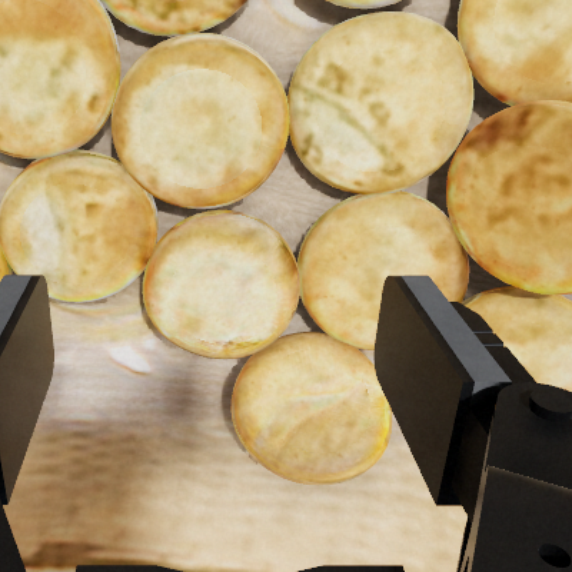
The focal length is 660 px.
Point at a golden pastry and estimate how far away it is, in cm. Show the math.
Pixel: (549, 189)
Endpoints: (546, 100), (546, 294)
Apparent span = 294 − 100 = 194 px
Physical span ≈ 9.8 cm
Distance = focal length × physical span / apparent span = 660 × 9.8 / 194 = 33.3 cm
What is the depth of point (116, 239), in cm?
38.3
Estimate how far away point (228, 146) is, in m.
0.36
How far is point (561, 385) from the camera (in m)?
0.37
